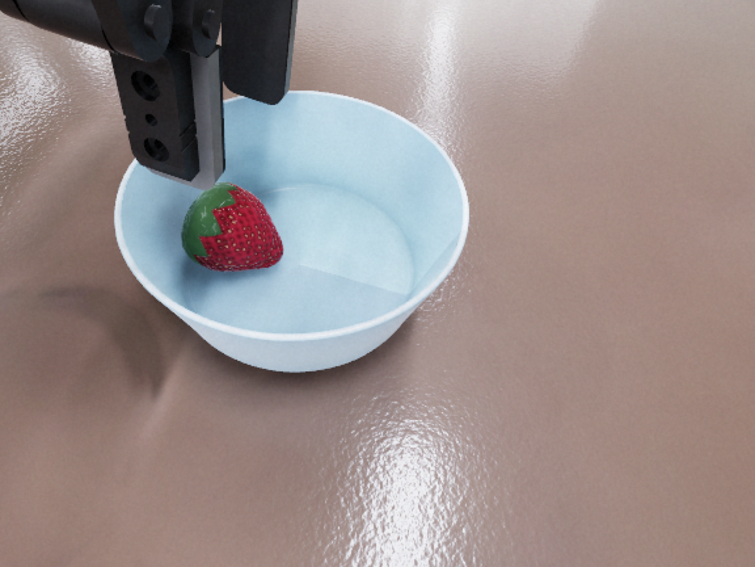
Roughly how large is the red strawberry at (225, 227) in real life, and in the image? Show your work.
Physical size ≈ 3.4 cm
Edges: (182, 227), (274, 227)
Size in the image = 274 - 182 = 92 px
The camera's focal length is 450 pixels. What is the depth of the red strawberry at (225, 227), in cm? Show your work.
Distance from the camera = focal length · physical size / size in the image = 450 · 3.4 / 92 = 16.6 cm
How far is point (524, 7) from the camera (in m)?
0.363
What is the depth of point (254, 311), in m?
0.173
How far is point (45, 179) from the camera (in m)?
0.217
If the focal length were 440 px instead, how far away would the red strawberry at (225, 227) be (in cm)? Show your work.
Distance from the camera = focal length · physical size / size in the image = 440 · 3.4 / 92 = 16.3 cm
